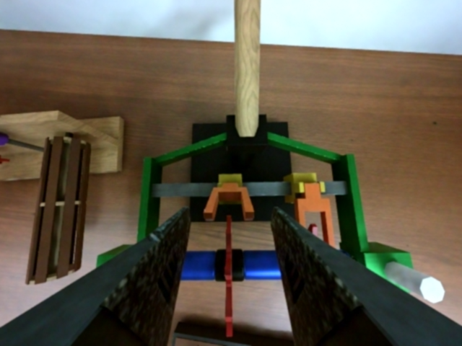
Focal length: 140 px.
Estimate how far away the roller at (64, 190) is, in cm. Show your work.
Real size ≈ 17.2 cm
Edge pixels: (52, 280), (72, 137)
Apparent size = √((72 − 52)² + (280 − 137)²) = 144 px
Distance = focal length × real size ÷ apparent size = 140 × 17.2 ÷ 144 = 16.7 cm
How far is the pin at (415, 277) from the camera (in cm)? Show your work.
Real size ≈ 1.4 cm
Edge pixels: (410, 290), (419, 271)
Apparent size = √((419 − 410)² + (290 − 271)²) = 21 px
Distance = focal length × real size ÷ apparent size = 140 × 1.4 ÷ 21 = 9.3 cm
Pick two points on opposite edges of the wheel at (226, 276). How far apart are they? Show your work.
Real size ≈ 2.3 cm
Edge pixels: (214, 276), (243, 276)
Apparent size = 243 − 214 = 29 px
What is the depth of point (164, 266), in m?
0.062
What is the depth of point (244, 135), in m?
0.137
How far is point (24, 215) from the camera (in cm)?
25.9
